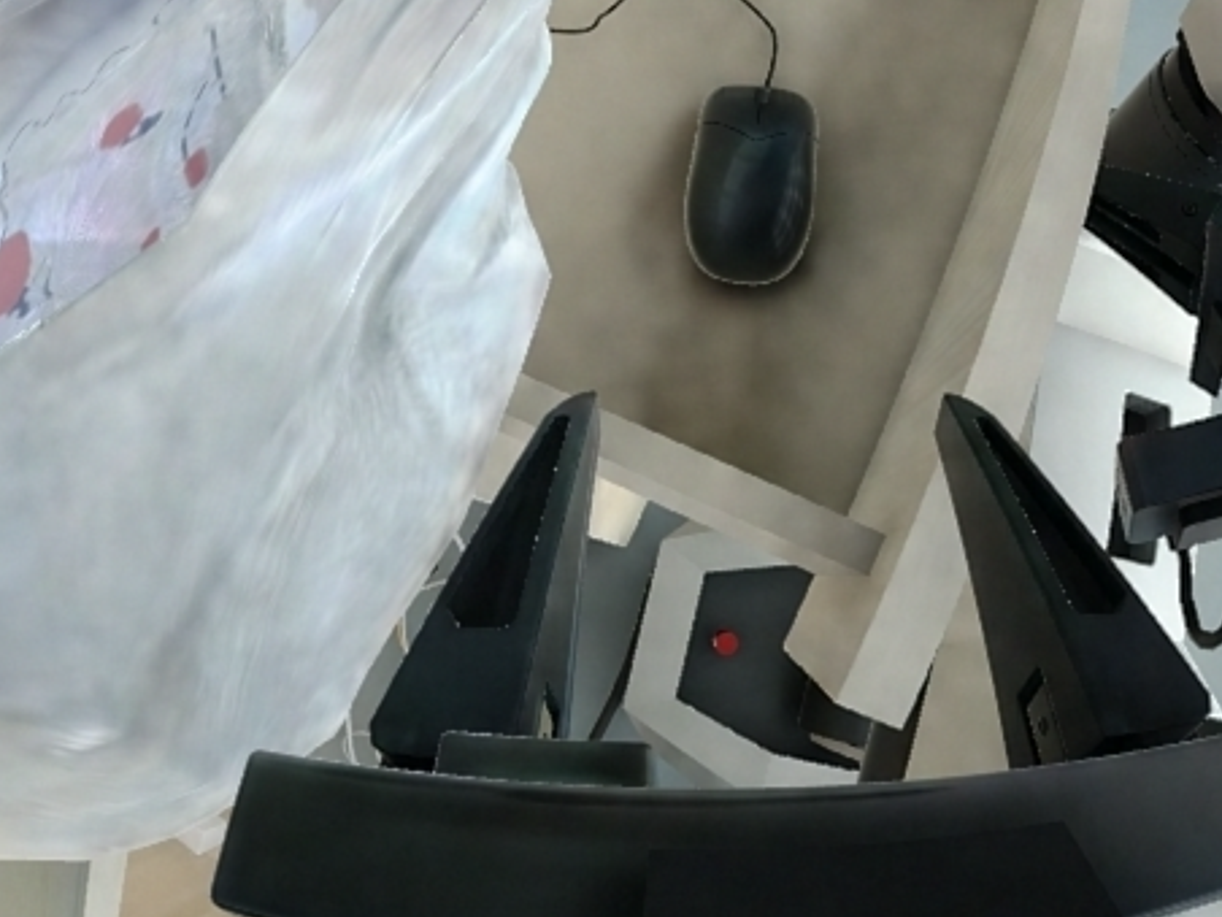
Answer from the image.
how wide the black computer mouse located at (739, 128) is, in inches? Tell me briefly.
The black computer mouse located at (739, 128) is approximately 2.0 inches in width.
